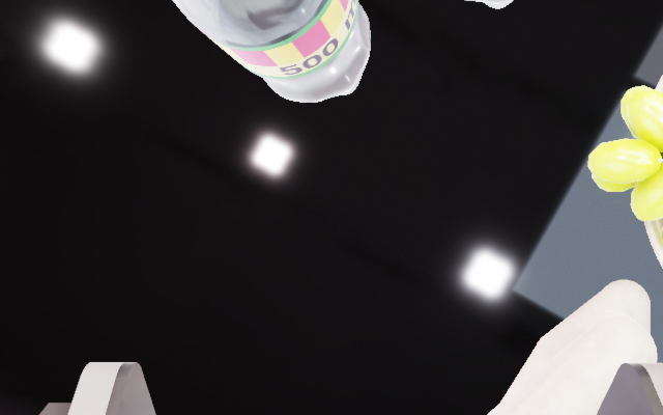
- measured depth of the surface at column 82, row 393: 0.093 metres
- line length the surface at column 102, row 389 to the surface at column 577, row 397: 0.147 metres
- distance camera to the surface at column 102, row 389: 0.093 metres
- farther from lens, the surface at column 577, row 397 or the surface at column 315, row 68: the surface at column 315, row 68
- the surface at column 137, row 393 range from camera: 0.099 metres
